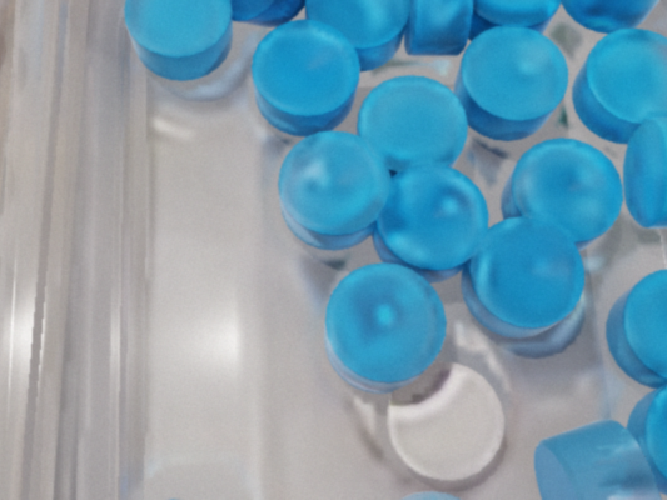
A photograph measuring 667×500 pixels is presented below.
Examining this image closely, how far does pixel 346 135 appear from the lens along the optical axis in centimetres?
15.0

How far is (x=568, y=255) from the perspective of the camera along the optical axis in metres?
0.146

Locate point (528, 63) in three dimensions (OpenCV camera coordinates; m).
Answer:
(0.034, -0.033, 0.156)

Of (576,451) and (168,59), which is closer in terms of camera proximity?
(576,451)

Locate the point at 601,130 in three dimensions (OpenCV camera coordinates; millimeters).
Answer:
(48, -21, 161)

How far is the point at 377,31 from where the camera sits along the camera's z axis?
0.513ft

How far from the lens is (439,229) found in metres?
0.148

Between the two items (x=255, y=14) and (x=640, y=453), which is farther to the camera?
(x=255, y=14)

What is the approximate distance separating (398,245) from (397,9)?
44mm

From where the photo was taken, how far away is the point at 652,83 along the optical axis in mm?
156

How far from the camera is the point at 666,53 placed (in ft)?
0.519

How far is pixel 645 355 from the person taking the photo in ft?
0.464

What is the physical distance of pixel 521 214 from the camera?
148mm

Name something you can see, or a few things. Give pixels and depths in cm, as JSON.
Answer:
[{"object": "blue chocolate", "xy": [521, 93], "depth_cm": 15.4}, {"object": "white disc", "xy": [452, 439], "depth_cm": 14.2}]

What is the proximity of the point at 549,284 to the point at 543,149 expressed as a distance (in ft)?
0.077

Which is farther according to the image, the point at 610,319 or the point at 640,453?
the point at 610,319
